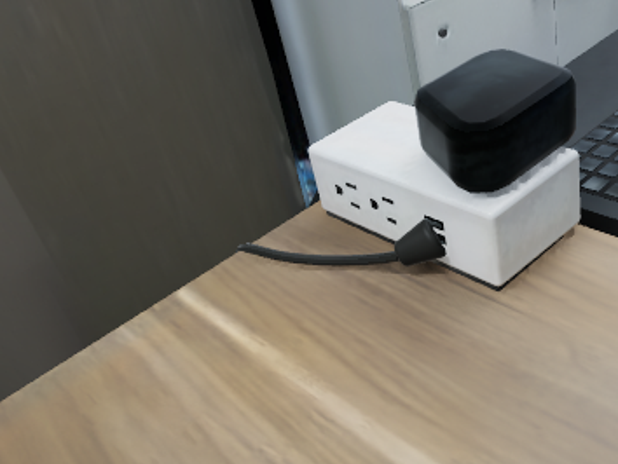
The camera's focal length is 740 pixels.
the black power adapter aperture needed (centimeters): 8.0
depth of the white power strip at pixel [531, 217] (centimeters): 36.4
